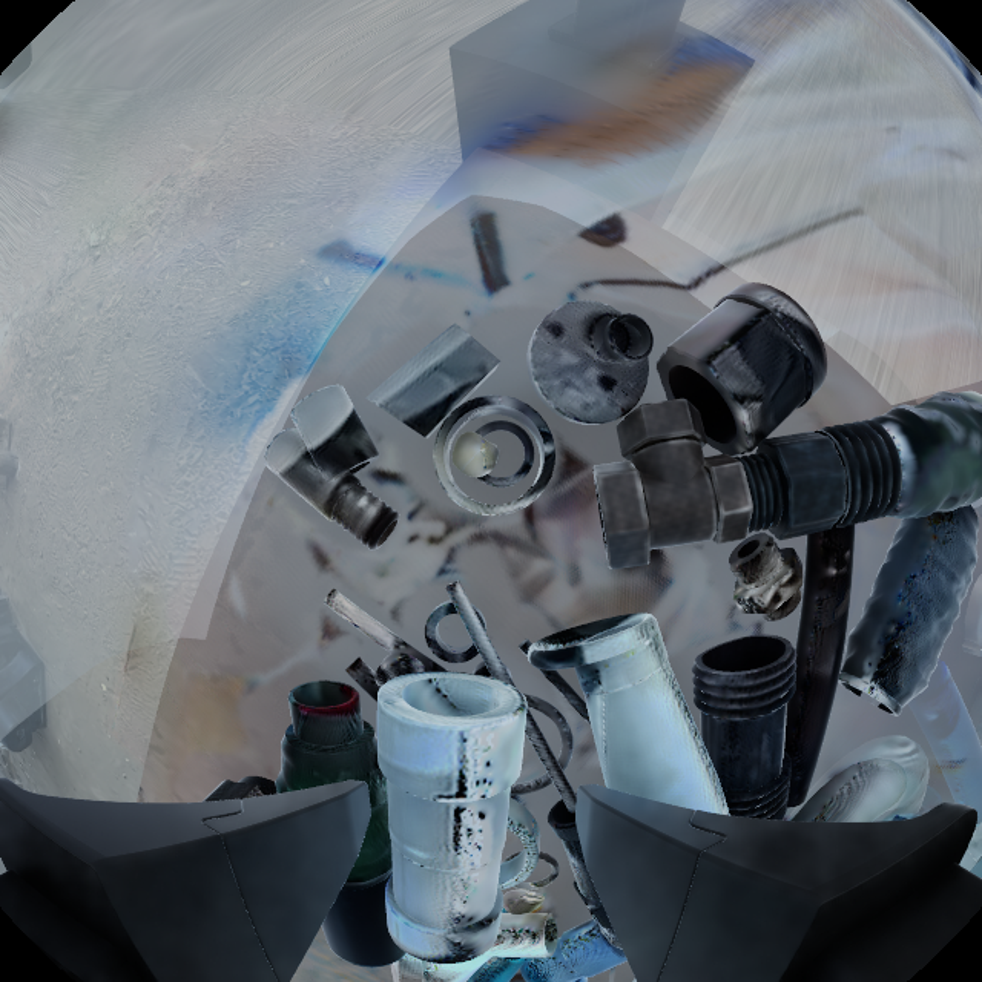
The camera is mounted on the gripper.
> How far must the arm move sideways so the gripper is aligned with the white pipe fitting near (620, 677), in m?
In the left-right direction, the white pipe fitting near (620, 677) is displaced from the claw by 0.038 m right.
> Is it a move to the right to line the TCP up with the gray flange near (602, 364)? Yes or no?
yes
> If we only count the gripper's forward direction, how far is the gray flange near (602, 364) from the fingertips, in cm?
The remaining forward travel before the fingers are even with the gray flange near (602, 364) is 2.6 cm.
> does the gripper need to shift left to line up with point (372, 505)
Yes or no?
yes
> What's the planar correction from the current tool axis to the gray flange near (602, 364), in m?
The sideways and vertical offset from the gripper's axis to the gray flange near (602, 364) is 0.036 m right and 0.110 m up.
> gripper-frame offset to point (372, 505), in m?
Measured from the fingertips in gripper coordinates, point (372, 505) lies 0.032 m left, 0.070 m up and 0.040 m forward.
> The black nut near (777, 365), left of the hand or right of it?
The black nut near (777, 365) is positioned to the gripper's right.
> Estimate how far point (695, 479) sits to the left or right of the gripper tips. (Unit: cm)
Taken left-right from the claw, point (695, 479) is located 5.9 cm right.
